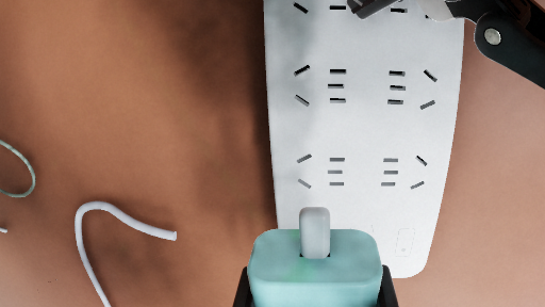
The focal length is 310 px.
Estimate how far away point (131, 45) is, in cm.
14.0
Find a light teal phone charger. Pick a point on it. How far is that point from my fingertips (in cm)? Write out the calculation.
Where the fingertips would meet: pixel (315, 279), depth ≈ 11.3 cm
Light teal phone charger: pixel (297, 281), depth ≈ 8.6 cm
Ahead = object depth − fingertip depth = 8.6 − 11.3 = -2.7 cm
Right of the fingertips ≈ -0.5 cm
Down from the fingertips ≈ -0.8 cm
Straight-line distance = √(ahead² + right² + down²) = √((-2.7)² + (-0.5)² + (-0.8)²) = 2.9 cm
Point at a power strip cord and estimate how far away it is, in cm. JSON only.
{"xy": [108, 206], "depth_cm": 18.6}
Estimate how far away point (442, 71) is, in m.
0.12
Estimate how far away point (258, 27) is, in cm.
13.8
